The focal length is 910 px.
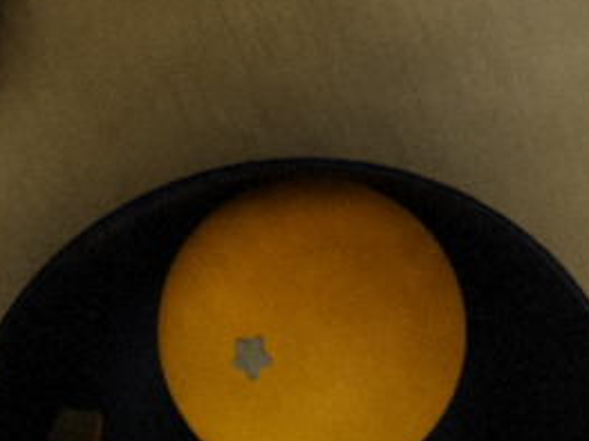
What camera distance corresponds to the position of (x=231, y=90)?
0.891ft

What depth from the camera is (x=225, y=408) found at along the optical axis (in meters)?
0.208

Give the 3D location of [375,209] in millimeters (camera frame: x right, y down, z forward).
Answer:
(18, -2, 210)

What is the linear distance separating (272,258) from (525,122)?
11.5cm

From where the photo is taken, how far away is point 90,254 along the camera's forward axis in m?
0.233

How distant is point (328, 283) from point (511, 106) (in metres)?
0.112

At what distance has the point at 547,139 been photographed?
284 millimetres

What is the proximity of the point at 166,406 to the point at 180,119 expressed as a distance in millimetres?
90

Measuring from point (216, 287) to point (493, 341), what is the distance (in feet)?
0.338

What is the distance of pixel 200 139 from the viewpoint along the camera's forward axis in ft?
0.898

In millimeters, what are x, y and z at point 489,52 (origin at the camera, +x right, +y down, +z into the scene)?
(56, -49, 277)

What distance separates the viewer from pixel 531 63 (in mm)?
278

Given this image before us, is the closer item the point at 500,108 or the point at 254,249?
the point at 254,249

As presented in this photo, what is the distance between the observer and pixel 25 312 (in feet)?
0.712

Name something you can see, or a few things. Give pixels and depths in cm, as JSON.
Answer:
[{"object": "orange", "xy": [334, 354], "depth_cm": 19.5}]

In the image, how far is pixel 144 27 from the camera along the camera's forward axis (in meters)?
0.265
